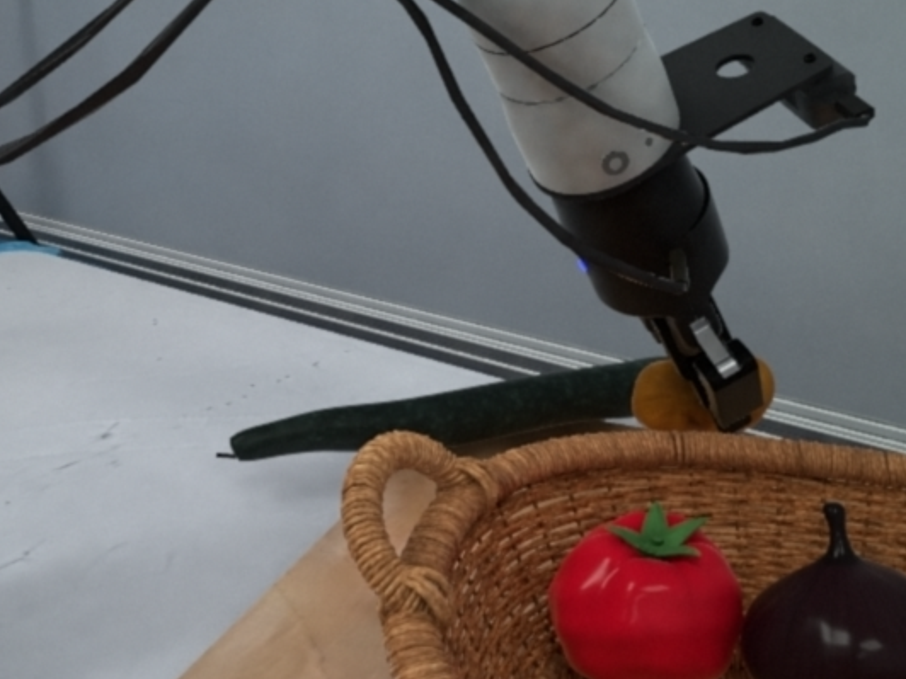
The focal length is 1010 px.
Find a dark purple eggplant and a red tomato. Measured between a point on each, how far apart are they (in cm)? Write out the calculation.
Dark purple eggplant: pixel (811, 627), depth ≈ 38.7 cm
Red tomato: pixel (675, 601), depth ≈ 40.1 cm
Offset across the image ≈ 5.0 cm
Depth offset = 40.1 - 38.7 = 1.4 cm
Straight-line distance = sqrt(offset across the image^2 + depth offset^2) = sqrt(5.0^2 + 1.4^2) = 5.2 cm
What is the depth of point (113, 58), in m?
1.34
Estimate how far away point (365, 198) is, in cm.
115.8
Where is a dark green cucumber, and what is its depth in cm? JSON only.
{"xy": [464, 424], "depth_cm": 66.3}
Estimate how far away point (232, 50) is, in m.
1.21
